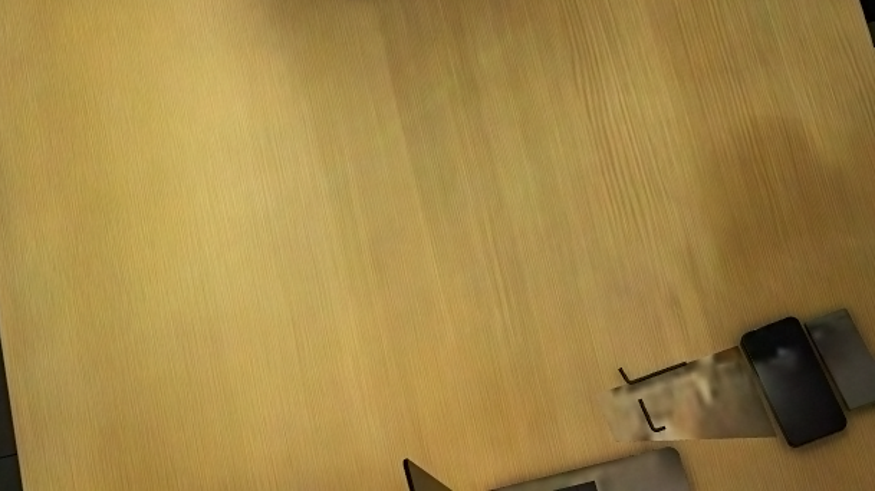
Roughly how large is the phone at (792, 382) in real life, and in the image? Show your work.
Actual size ≈ 11.8 cm
Edges: (765, 325), (820, 439)
Size in the image = √((820 - 765)² + (439 - 325)²) = 127 px
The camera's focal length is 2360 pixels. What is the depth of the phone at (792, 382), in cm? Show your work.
Distance = focal length · actual size / size in the image = 2360 · 11.8 / 127 = 219.3 cm
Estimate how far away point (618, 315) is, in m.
2.25
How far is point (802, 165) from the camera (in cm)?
230.9
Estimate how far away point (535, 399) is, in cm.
222.5
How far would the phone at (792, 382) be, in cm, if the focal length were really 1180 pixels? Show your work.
Distance = focal length · actual size / size in the image = 1180 · 11.8 / 127 = 109.6 cm
